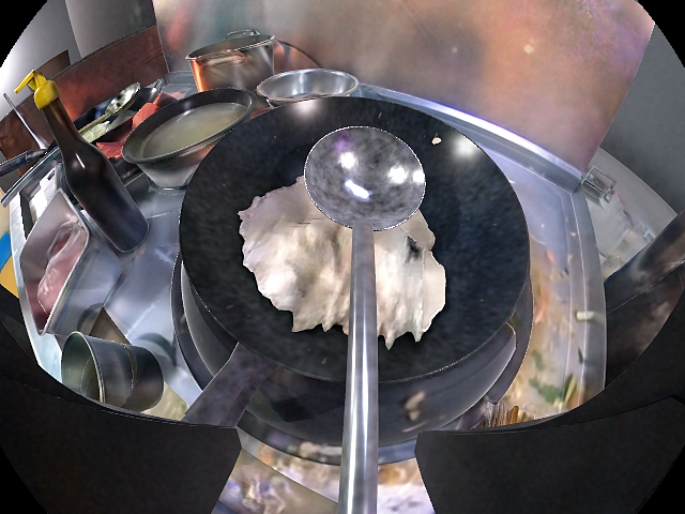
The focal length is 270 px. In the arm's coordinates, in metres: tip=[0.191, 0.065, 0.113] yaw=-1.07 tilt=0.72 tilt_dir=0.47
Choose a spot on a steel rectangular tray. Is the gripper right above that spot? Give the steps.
Steel rectangular tray: at (86, 300)
Where the gripper would land: (331, 430)
Offset right in the image ~ -0.340 m
Offset up in the image ~ 0.100 m
Image right, in the arm's axes = (cos(yaw), sin(yaw)) = (cos(-1.07), sin(-1.07)) = (0.480, -0.877)
Image up, in the arm's axes = (-sin(yaw), cos(yaw)) = (0.877, 0.480)
Move = offset right * image right + offset up * image up = -0.340 * (0.480, -0.877) + 0.100 * (0.877, 0.480) = (-0.076, 0.346) m
Target = tip + move = (0.191, 0.065) + (-0.076, 0.346) = (0.115, 0.411) m
Distance to move = sqrt((-0.076)**2 + 0.346**2) = 0.354 m
Lined up (within 0.02 m)? 0.354 >= 0.02, so no
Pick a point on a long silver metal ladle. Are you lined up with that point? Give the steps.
Long silver metal ladle: at (337, 178)
Where the gripper would land: (331, 430)
Offset right in the image ~ 0.003 m
Offset up in the image ~ 0.248 m
Image right, in the arm's axes = (cos(yaw), sin(yaw)) = (cos(-1.07), sin(-1.07)) = (0.480, -0.877)
Image up, in the arm's axes = (-sin(yaw), cos(yaw)) = (0.877, 0.480)
Move = offset right * image right + offset up * image up = 0.003 * (0.480, -0.877) + 0.248 * (0.877, 0.480) = (0.219, 0.116) m
Target = tip + move = (0.191, 0.065) + (0.219, 0.116) = (0.410, 0.181) m
Distance to move = sqrt(0.219**2 + 0.116**2) = 0.248 m
Lined up (within 0.02 m)? 0.248 >= 0.02, so no
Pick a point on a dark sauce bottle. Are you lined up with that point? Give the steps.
Dark sauce bottle: at (96, 178)
Where the gripper would land: (331, 430)
Offset right in the image ~ -0.310 m
Offset up in the image ~ 0.227 m
Image right, in the arm's axes = (cos(yaw), sin(yaw)) = (cos(-1.07), sin(-1.07)) = (0.480, -0.877)
Image up, in the arm's axes = (-sin(yaw), cos(yaw)) = (0.877, 0.480)
Move = offset right * image right + offset up * image up = -0.310 * (0.480, -0.877) + 0.227 * (0.877, 0.480) = (0.050, 0.381) m
Target = tip + move = (0.191, 0.065) + (0.050, 0.381) = (0.241, 0.446) m
Distance to move = sqrt(0.050**2 + 0.381**2) = 0.384 m
Lined up (within 0.02 m)? 0.384 >= 0.02, so no
